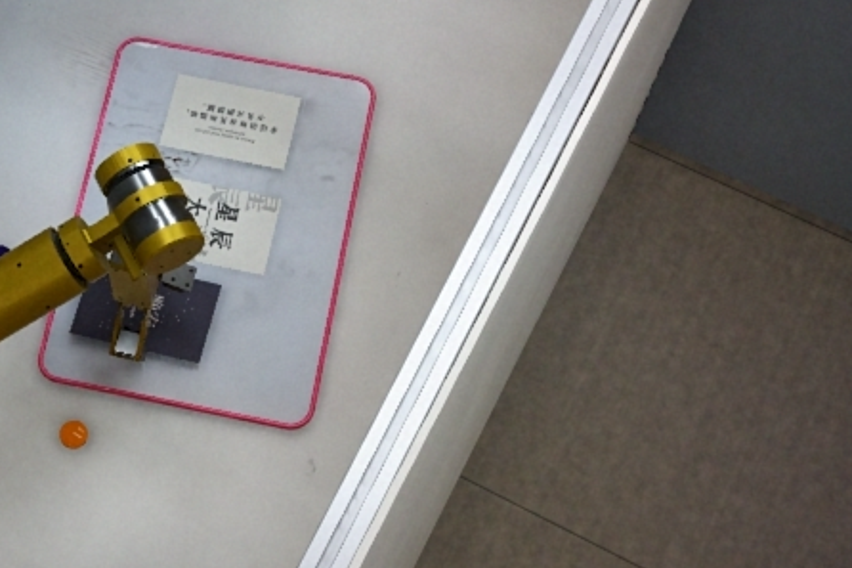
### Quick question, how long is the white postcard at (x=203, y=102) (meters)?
0.14 meters.

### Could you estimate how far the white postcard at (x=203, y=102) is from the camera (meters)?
2.16 meters.

